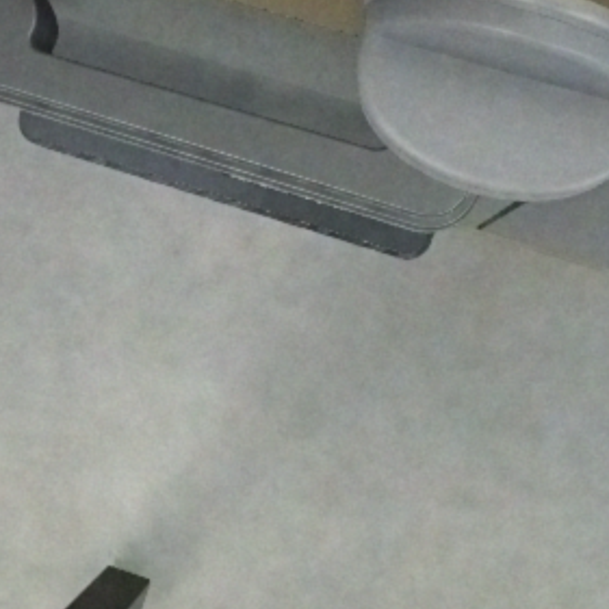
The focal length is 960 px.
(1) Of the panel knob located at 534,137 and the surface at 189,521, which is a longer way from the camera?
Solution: surface at 189,521
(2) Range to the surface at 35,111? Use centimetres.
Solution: 25.2
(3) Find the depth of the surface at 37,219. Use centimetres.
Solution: 73.3
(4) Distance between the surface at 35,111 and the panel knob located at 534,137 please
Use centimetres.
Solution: 14.6
